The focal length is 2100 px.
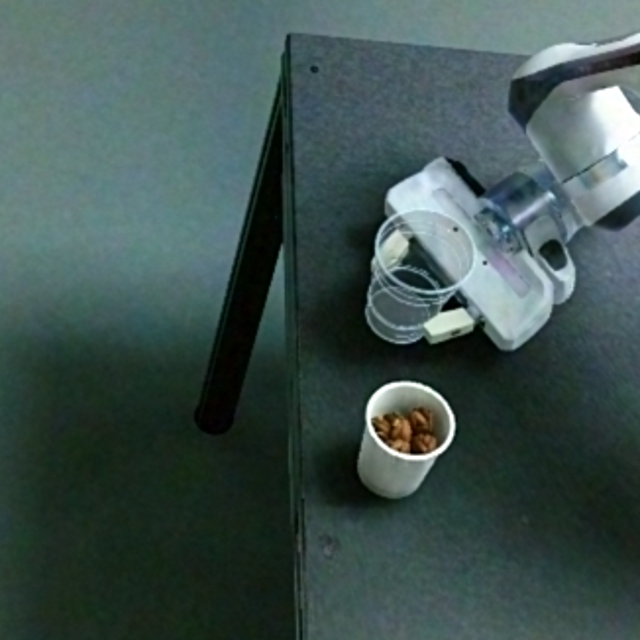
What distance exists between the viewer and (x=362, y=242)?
2.15m

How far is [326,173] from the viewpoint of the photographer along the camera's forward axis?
7.197ft

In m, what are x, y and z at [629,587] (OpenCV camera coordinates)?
(0.293, 0.254, 1.980)

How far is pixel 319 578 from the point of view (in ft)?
6.32

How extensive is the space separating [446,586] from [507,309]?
0.28 metres

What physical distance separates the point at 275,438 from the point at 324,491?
0.94 meters

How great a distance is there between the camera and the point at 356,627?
190.5cm

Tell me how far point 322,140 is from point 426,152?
0.11m

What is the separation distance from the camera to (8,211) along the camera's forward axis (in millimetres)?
3052

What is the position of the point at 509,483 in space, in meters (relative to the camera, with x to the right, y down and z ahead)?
(0.183, 0.158, 2.021)

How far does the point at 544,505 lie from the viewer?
2014 millimetres

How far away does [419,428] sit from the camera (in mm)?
1954

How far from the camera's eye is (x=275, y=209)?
98.60 inches

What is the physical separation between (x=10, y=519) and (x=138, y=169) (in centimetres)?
62.4
